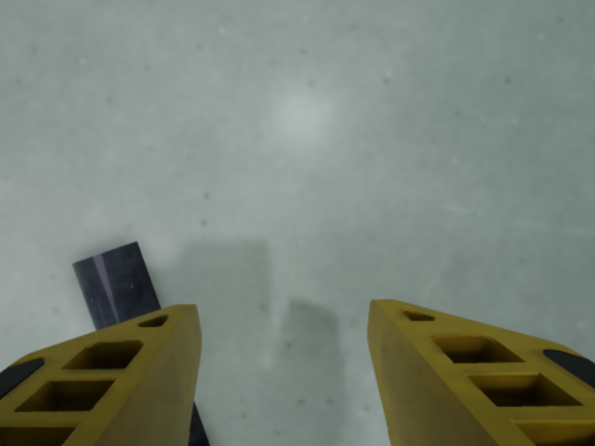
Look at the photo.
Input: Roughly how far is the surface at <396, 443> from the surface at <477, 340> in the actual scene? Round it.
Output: ~1 inch
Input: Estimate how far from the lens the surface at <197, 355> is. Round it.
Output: ~4 inches
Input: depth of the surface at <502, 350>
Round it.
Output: ~3 inches
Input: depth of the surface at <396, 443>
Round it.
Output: ~3 inches
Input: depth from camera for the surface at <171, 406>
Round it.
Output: ~3 inches
